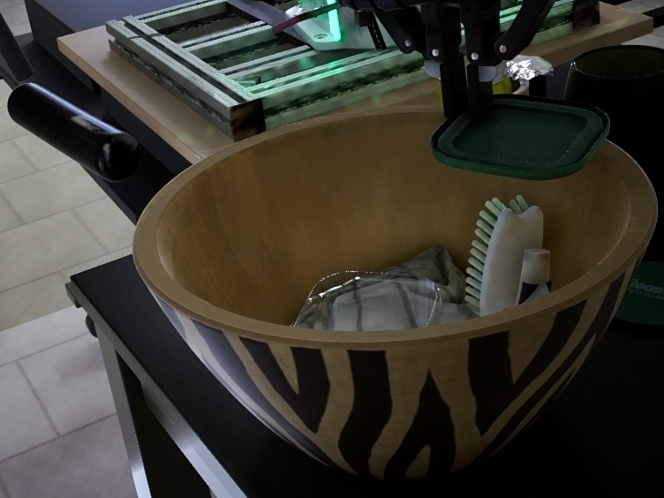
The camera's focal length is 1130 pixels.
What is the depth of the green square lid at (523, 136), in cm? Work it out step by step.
Physical size ≈ 10.0 cm
Edge pixels: (439, 126), (600, 146)
Size in pixels = sqrt((600 - 439)^2 + (146 - 126)^2) = 162 px
Distance = focal length * physical size / size in pixels = 1130 * 10.0 / 162 = 69.8 cm
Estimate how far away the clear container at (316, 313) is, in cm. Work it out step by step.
Physical size ≈ 8.8 cm
Edge pixels: (306, 301), (444, 299)
Size in pixels = sqrt((444 - 306)^2 + (301 - 299)^2) = 138 px
Distance = focal length * physical size / size in pixels = 1130 * 8.8 / 138 = 72.1 cm
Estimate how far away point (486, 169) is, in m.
0.650
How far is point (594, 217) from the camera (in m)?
0.716
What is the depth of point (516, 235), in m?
0.731
